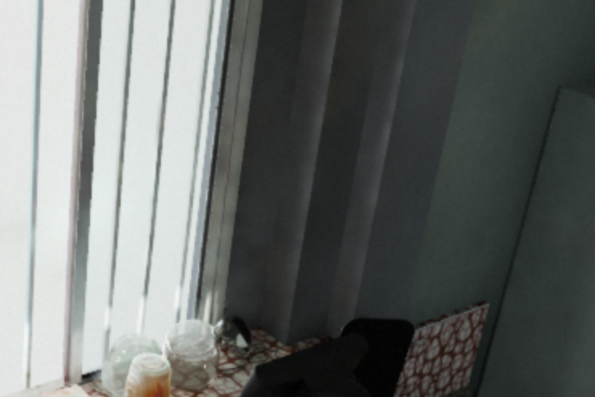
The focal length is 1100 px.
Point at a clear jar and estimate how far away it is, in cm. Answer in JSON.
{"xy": [195, 343], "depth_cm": 211.6}
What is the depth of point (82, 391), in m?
2.091
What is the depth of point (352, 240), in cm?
230.3
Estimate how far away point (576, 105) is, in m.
2.410
